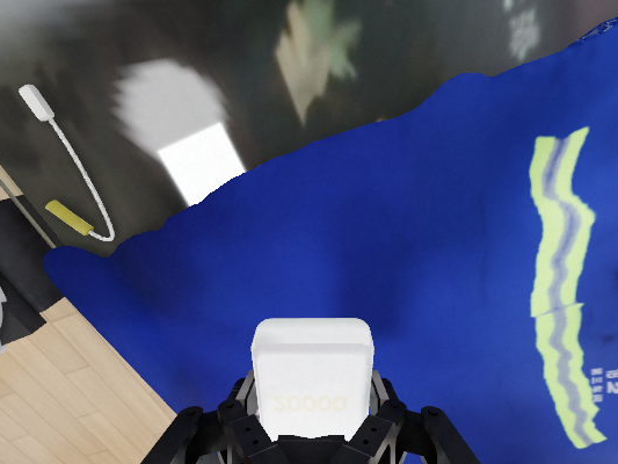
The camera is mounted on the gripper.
camera depth of the yellow-tipped white cord at (56, 207) (cm) = 31.0
distance camera to point (555, 251) (cm) = 30.9
point (160, 234) to the yellow-tipped white cord at (56, 207) dist (cm) = 10.6
point (615, 428) vs point (516, 72) nearer = point (516, 72)
point (160, 234) distance to camera (cm) = 32.1
point (109, 323) depth (cm) = 36.7
